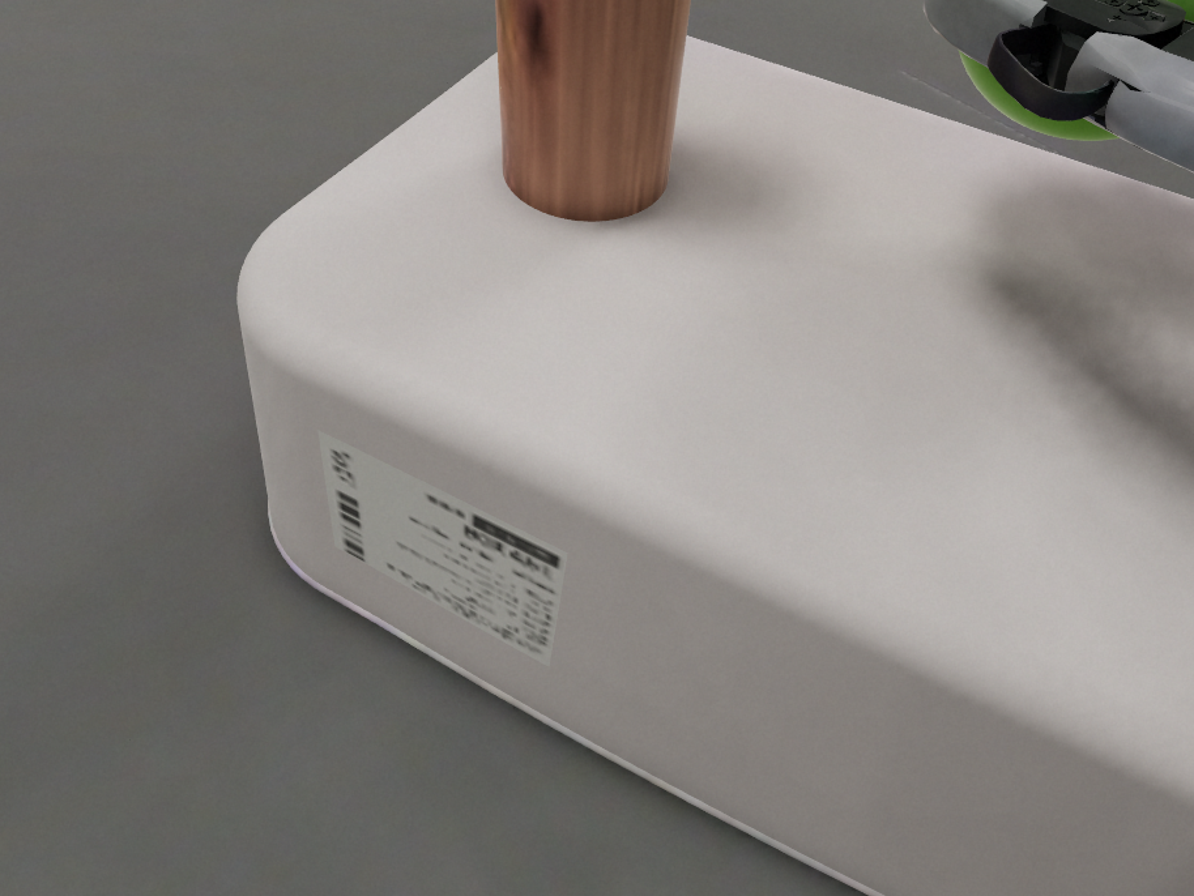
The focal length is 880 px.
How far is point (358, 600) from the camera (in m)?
0.240
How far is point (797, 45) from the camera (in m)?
0.488
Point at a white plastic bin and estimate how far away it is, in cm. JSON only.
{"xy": [1020, 579], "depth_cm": 16.6}
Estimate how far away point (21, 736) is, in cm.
21.6
